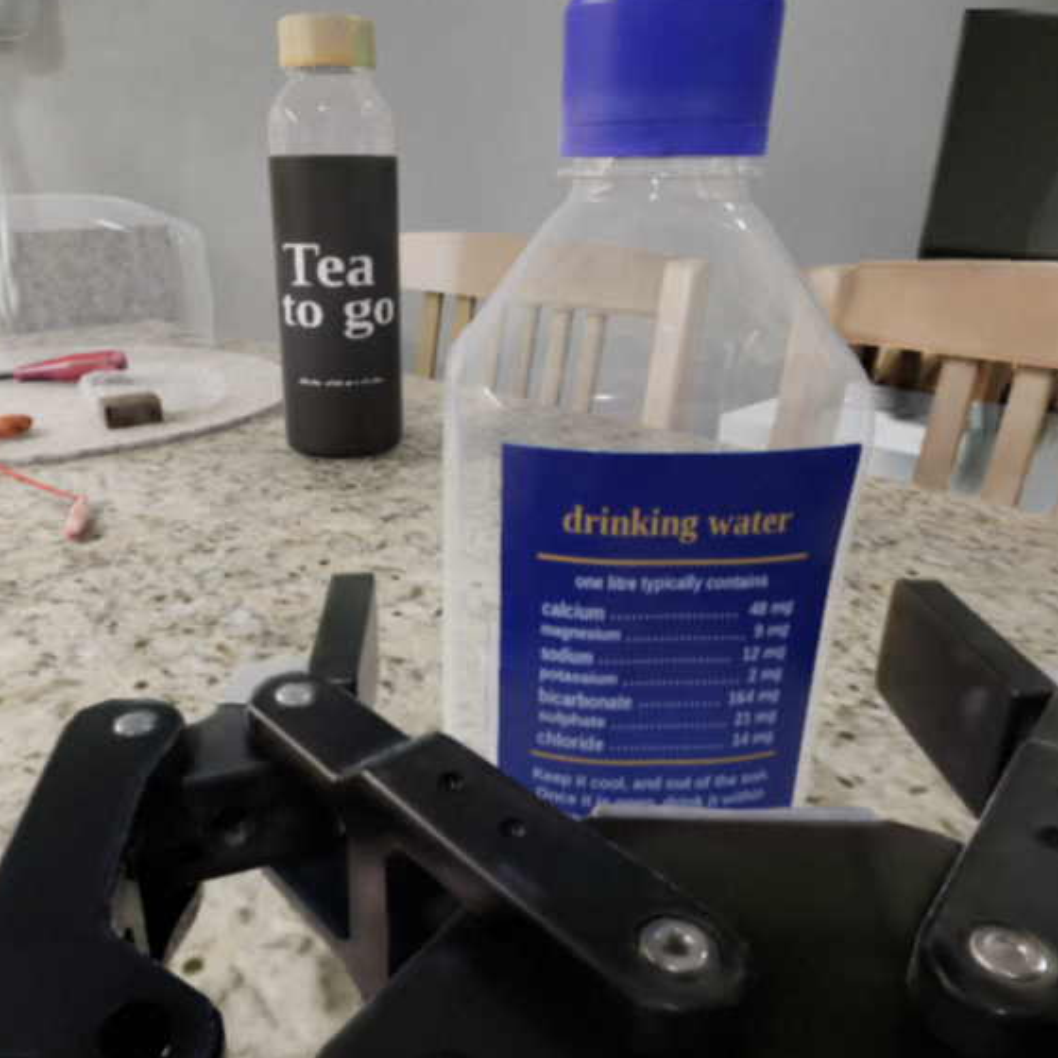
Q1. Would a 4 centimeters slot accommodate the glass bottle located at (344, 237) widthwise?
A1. Nope.

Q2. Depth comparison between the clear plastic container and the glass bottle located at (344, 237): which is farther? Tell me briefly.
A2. The clear plastic container is more distant.

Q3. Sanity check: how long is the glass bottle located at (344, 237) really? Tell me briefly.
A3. Somewhere around 20.5 centimeters.

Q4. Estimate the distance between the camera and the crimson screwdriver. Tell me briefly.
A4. 69.4 centimeters or so.

